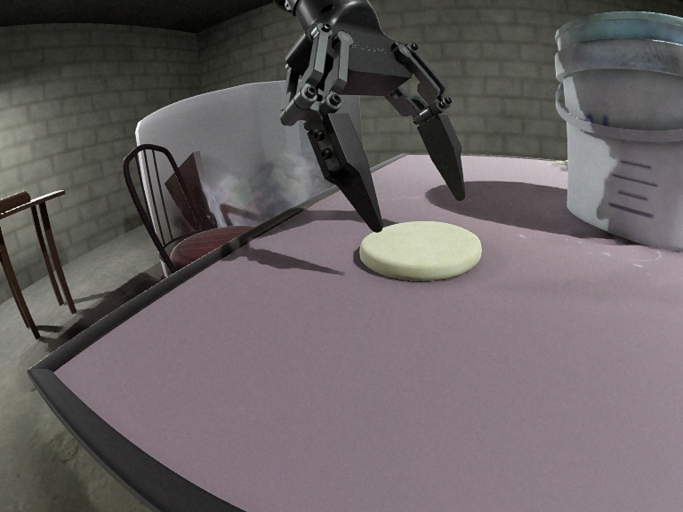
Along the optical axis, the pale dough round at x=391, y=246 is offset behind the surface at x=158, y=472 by 0.118 metres.
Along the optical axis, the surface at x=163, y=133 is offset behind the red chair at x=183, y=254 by 0.273 metres.
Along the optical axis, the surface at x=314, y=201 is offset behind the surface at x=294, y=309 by 0.199 metres.
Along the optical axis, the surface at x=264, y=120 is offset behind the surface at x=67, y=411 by 1.168 metres.
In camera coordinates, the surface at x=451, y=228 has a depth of 0.205 metres.
